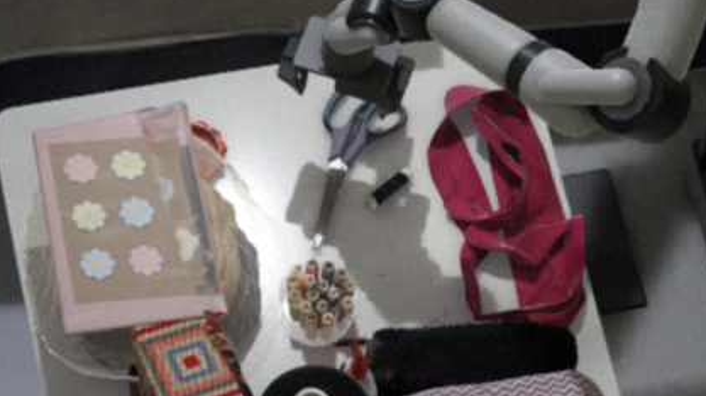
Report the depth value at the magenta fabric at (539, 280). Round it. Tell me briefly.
The depth is 4.5 m.
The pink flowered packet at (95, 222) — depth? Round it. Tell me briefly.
Approximately 4.4 m.
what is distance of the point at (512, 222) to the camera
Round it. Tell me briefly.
The point at (512, 222) sits about 4.5 m away.
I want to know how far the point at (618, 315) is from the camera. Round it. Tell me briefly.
5.1 m from the camera.
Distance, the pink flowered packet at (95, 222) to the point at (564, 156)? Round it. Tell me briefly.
Around 1.0 m.
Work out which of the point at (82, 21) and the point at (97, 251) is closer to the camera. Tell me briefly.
The point at (97, 251).
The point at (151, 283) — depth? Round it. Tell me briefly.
It's about 4.3 m away.
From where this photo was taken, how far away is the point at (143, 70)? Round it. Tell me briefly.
Around 5.3 m.
